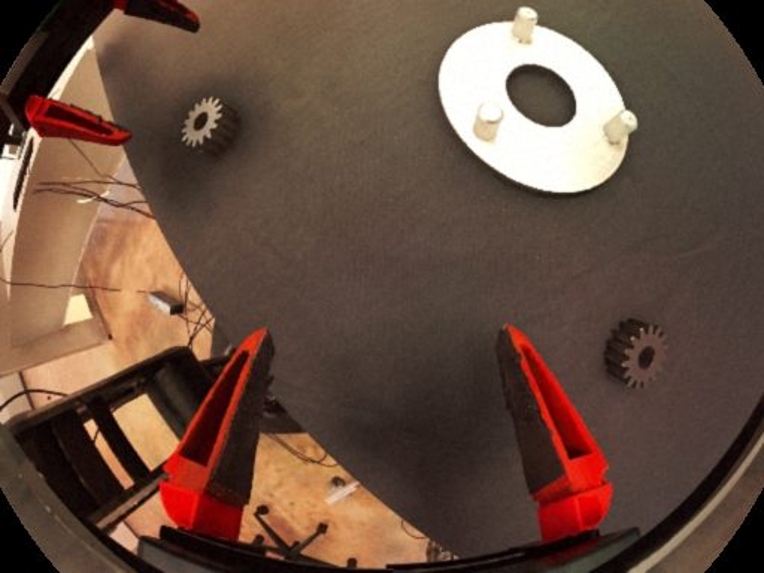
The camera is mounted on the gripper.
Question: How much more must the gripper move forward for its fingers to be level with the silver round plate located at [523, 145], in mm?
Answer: 102

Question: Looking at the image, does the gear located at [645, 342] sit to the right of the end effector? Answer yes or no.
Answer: Yes

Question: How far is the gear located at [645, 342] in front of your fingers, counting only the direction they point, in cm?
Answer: 0.9

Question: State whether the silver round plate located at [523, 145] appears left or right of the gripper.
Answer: right

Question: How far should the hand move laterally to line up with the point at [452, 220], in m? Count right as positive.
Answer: +0.041

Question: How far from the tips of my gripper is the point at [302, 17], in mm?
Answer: 270

